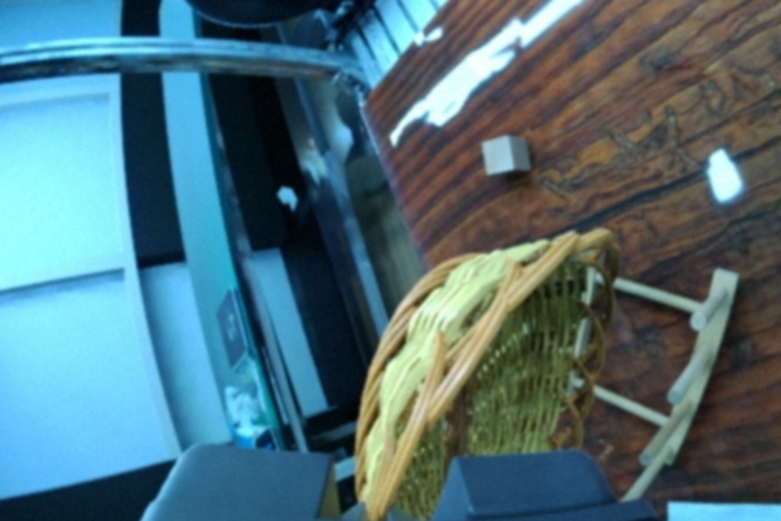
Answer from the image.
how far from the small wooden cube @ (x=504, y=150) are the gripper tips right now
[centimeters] 29.8
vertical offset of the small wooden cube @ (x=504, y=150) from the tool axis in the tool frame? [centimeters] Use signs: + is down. -12.7
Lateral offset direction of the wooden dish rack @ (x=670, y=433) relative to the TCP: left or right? right
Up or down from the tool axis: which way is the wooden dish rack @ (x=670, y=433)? down
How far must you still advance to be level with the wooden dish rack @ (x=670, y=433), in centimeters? 6.1
